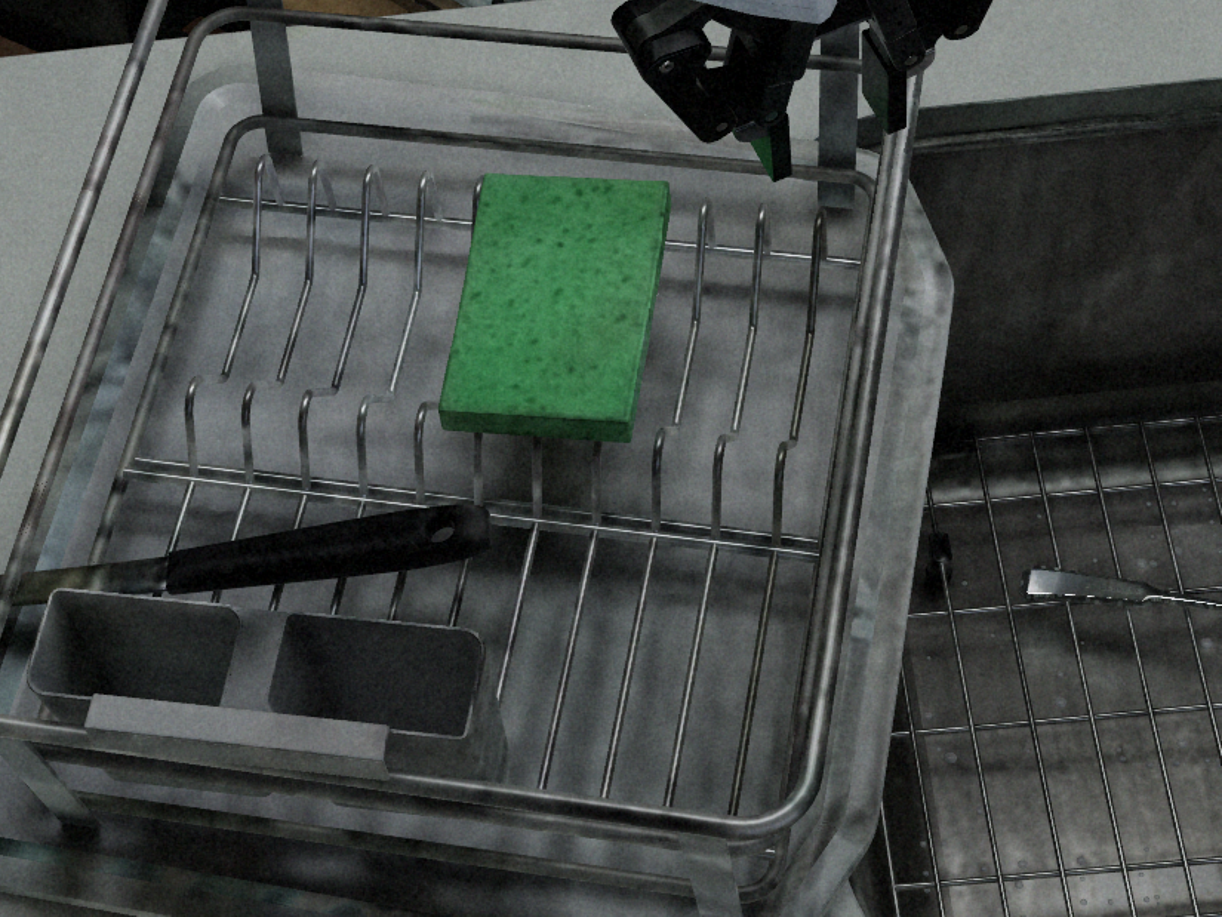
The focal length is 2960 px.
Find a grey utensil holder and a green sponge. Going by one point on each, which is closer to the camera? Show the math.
Grey utensil holder: at (259, 695), depth ≈ 99.9 cm
Green sponge: at (563, 322), depth ≈ 116.2 cm
Depths: 99.9 < 116.2
Closer to the camera: grey utensil holder
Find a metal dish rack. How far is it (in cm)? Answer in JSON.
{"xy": [480, 802], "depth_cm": 98.3}
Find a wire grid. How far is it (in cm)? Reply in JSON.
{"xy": [951, 445], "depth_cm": 145.5}
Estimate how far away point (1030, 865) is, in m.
1.340
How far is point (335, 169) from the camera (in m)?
1.320
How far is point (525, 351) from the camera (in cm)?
115.5
